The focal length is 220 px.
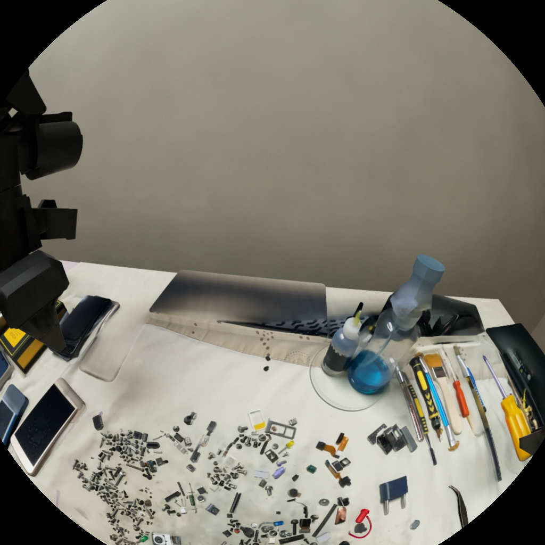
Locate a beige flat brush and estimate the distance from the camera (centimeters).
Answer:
(454,420), 17.4 centimeters

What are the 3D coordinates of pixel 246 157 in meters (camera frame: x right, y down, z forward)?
(-0.061, -0.266, 0.460)

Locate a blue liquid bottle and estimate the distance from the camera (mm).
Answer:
[413, 307], 172 mm

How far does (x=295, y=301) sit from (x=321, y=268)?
26.9 centimetres

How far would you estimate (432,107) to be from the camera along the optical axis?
0.333 m

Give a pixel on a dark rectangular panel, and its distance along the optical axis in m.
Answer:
(255, 314), 0.333 m

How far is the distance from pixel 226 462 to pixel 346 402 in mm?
156

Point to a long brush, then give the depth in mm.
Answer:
[465,372], 239 mm

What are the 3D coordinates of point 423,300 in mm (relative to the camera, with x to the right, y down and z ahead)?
(139, 26, 168)

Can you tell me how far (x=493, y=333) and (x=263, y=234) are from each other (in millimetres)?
632

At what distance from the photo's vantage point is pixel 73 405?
157 mm

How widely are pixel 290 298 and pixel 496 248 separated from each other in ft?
2.710

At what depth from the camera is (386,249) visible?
56.2cm

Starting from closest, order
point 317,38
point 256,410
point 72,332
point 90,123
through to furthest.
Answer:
point 256,410, point 72,332, point 317,38, point 90,123

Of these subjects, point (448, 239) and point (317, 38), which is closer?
point (317, 38)

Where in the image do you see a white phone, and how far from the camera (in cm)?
(62, 397), 15.9 cm

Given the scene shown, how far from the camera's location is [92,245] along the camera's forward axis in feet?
1.998

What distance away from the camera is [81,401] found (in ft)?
0.549

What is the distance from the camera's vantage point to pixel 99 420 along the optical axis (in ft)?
0.526

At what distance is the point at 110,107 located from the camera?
1.198 ft

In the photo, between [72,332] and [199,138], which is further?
[199,138]

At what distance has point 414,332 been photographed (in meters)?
0.176

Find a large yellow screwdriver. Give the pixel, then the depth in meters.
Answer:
[490, 370], 0.174 meters
